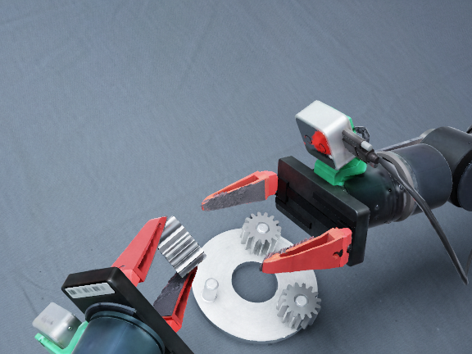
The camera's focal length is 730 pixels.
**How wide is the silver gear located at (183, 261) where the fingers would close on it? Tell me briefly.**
The estimated width of the silver gear located at (183, 261) is 2.6cm.

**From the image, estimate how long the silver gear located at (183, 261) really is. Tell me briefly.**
At full length, the silver gear located at (183, 261) measures close to 3.8cm.

